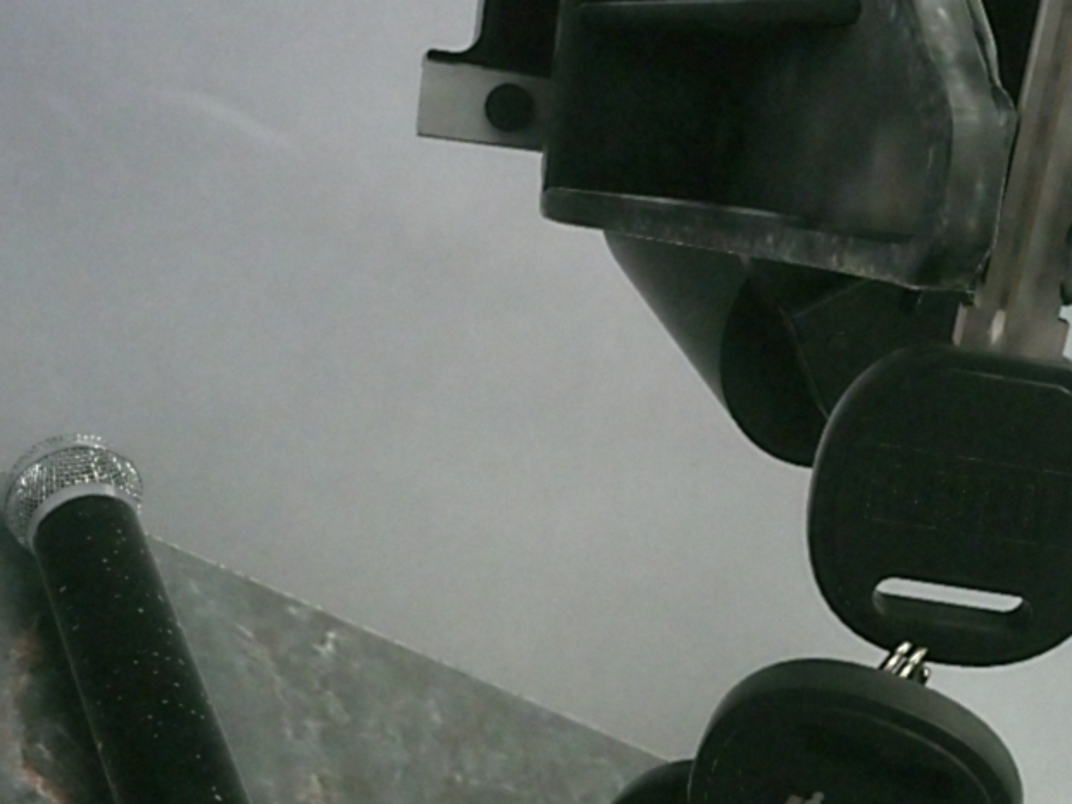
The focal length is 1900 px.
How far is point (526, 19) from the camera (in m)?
0.234
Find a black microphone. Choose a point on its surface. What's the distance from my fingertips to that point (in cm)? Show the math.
Where the fingertips would meet: at (838, 785), depth ~ 11.7 cm
Black microphone: at (93, 524), depth ~ 69.0 cm
Forward = object depth - fingertip depth = 69.0 - 11.7 = 57.3 cm
Right of the fingertips ~ -23.6 cm
Down from the fingertips ~ 2.0 cm
Distance = sqrt(forward**2 + right**2 + down**2) = sqrt(57.3**2 + (-23.6)**2 + 2.0**2) = 62.0 cm
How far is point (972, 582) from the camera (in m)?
0.158
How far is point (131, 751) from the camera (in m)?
0.606
